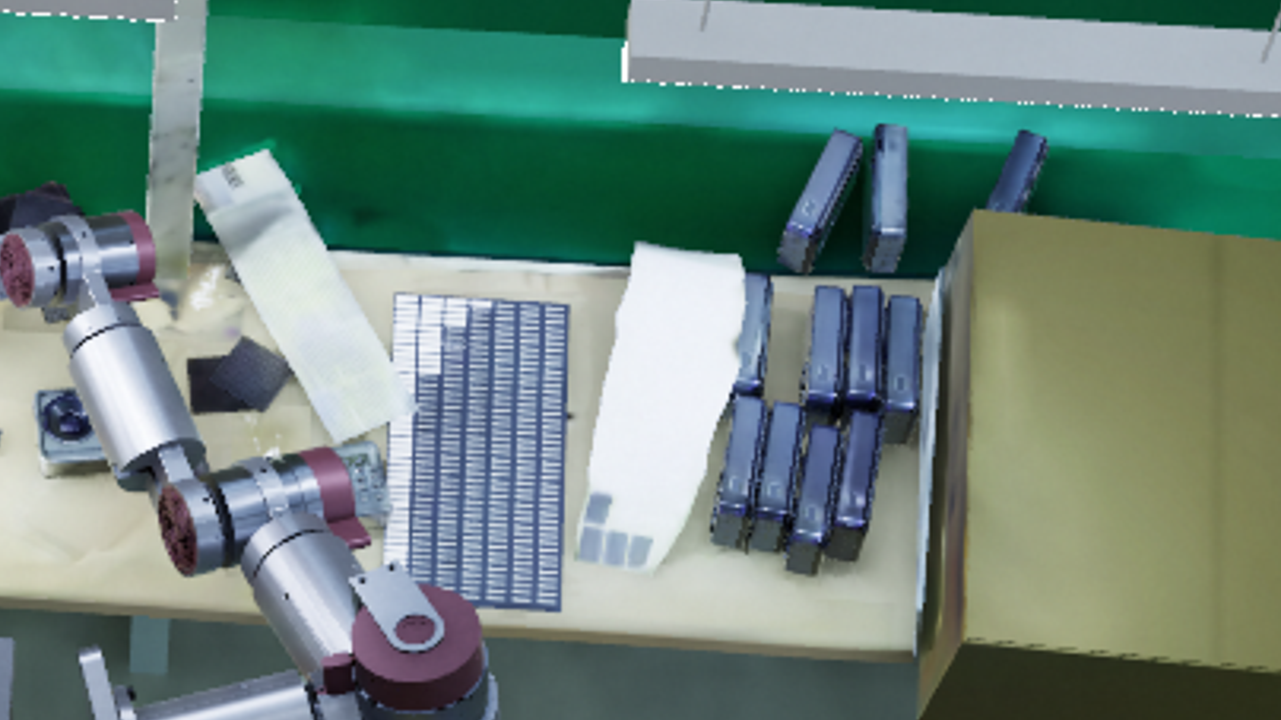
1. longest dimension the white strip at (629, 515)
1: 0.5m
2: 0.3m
2: 0.3m
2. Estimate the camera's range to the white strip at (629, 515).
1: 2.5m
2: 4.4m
2: 4.4m
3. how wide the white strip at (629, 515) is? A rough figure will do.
0.1m
